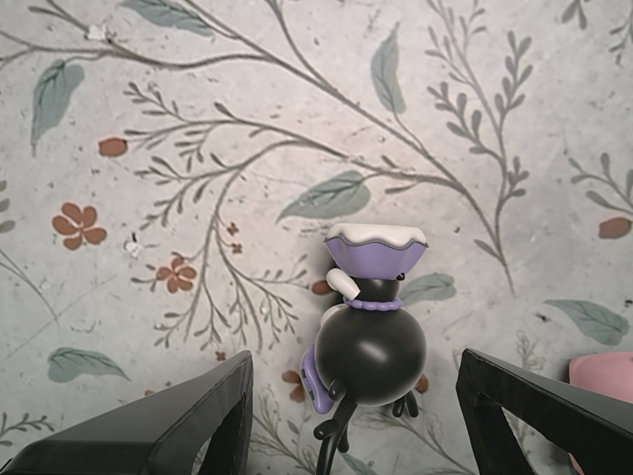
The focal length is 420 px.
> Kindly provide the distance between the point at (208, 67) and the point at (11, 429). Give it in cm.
approximately 14.5 cm
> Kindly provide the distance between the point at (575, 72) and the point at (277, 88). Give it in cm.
approximately 9.5 cm
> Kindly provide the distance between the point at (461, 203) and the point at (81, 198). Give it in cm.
approximately 12.6 cm
